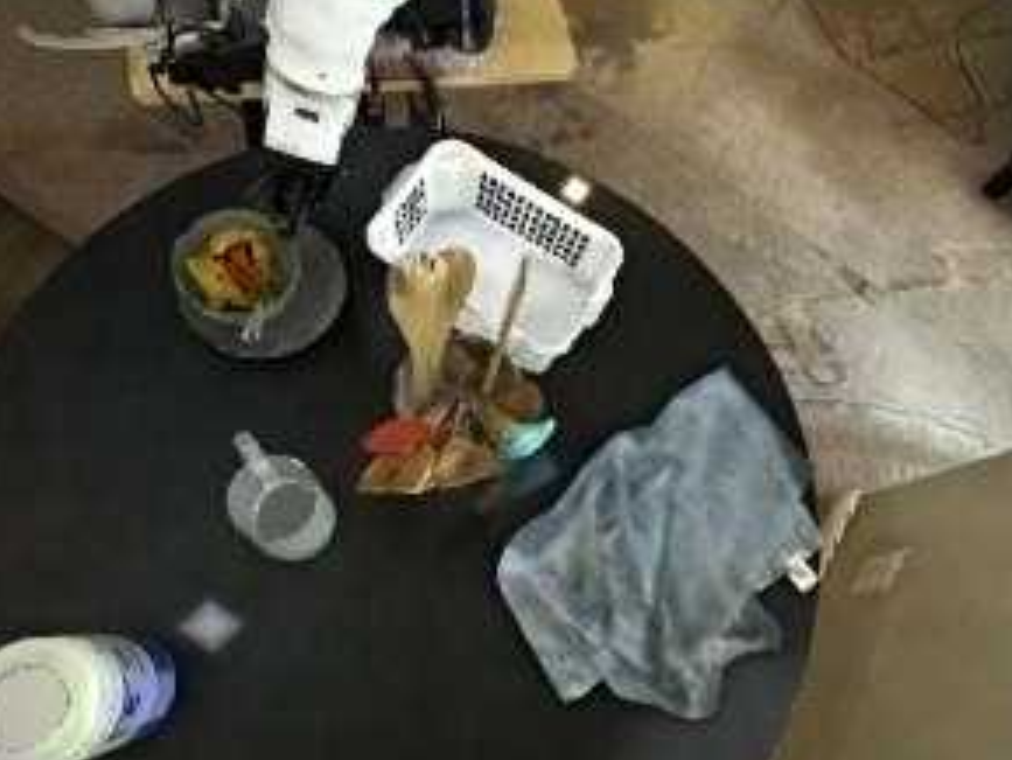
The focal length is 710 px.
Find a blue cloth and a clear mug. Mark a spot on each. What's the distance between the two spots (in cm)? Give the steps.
Blue cloth: pixel (618, 586), depth: about 87.5 cm
Clear mug: pixel (288, 495), depth: about 82.0 cm
Gap in the image plane: about 40.5 cm
Depth gap = 87.5 - 82.0 = 5.5 cm
Total distance = sqrt(gap in the image plane^2 + depth gap^2) = sqrt(40.5^2 + 5.5^2) = 40.9 cm
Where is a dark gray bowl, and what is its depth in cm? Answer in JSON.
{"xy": [285, 271], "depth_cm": 86.5}
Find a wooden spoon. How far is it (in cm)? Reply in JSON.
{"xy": [460, 292], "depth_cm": 73.0}
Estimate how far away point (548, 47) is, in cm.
115.9
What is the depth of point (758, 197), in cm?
206.9
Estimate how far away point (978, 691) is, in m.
1.021
